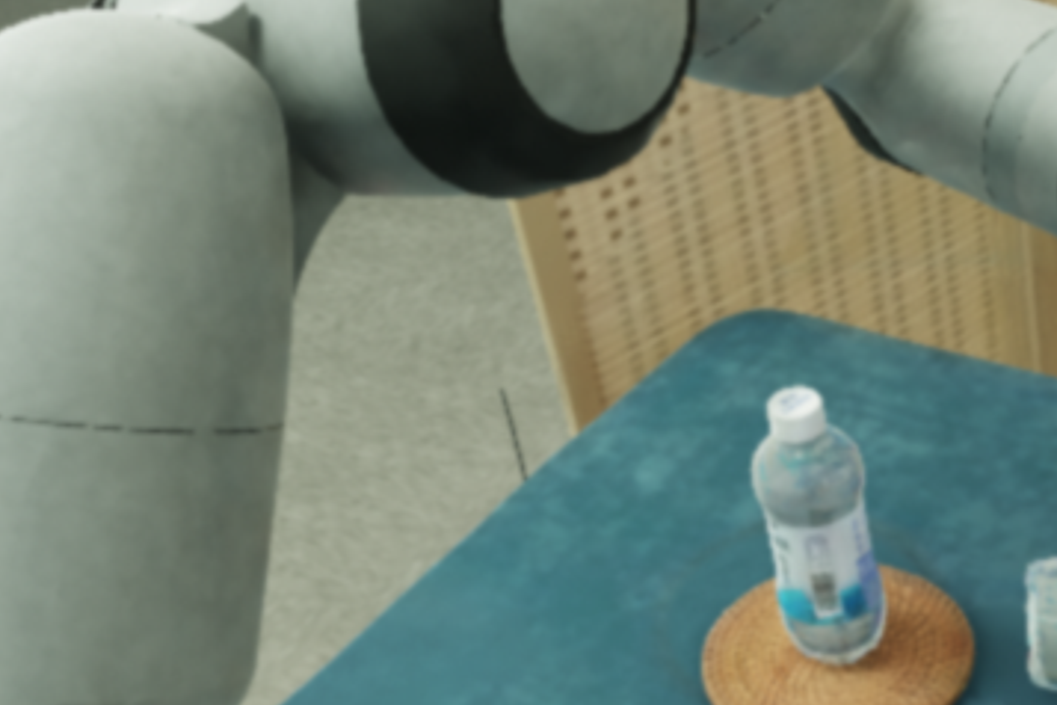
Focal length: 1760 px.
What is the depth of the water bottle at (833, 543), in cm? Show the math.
Physical span: about 5.5 cm
Edges: (773, 554), (869, 538)
Span in the image = sqrt((869 - 773)^2 + (554 - 538)^2) = 97 px
Depth = focal length * physical span / span in the image = 1760 * 5.5 / 97 = 99.8 cm
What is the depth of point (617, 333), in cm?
144.7
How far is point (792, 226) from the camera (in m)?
1.504
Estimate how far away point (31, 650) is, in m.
0.432
